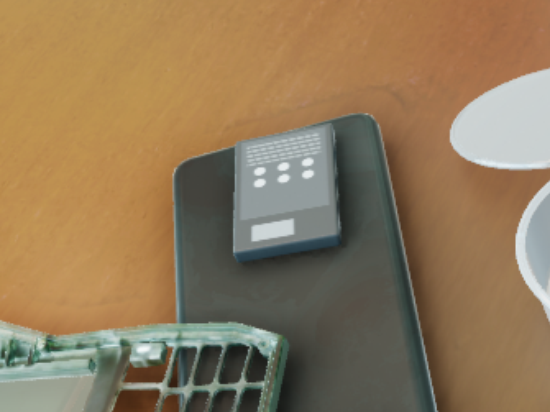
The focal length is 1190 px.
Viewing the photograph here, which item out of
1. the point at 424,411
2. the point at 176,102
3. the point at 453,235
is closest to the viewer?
the point at 424,411

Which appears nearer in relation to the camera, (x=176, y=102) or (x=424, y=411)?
(x=424, y=411)

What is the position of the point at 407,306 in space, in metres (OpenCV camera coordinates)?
(0.040, 0.030, 0.362)

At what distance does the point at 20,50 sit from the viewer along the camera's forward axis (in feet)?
1.756

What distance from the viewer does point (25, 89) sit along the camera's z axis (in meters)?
0.513

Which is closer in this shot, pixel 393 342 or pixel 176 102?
pixel 393 342

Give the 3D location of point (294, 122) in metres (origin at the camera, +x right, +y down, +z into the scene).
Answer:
(0.007, -0.032, 0.454)

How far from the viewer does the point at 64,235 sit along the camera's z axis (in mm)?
442

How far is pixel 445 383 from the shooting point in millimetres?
356

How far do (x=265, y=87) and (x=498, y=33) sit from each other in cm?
9.1

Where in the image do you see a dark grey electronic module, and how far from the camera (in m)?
(306, 202), 0.394 m

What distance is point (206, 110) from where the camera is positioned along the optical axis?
47.2cm

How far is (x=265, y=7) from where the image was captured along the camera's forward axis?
51.0 centimetres

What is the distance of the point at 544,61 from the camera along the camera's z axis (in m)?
0.443

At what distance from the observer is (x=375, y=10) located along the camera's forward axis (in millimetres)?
489

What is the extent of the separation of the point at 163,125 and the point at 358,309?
5.65 inches

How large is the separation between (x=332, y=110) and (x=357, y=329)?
119mm

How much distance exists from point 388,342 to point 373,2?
0.613ft
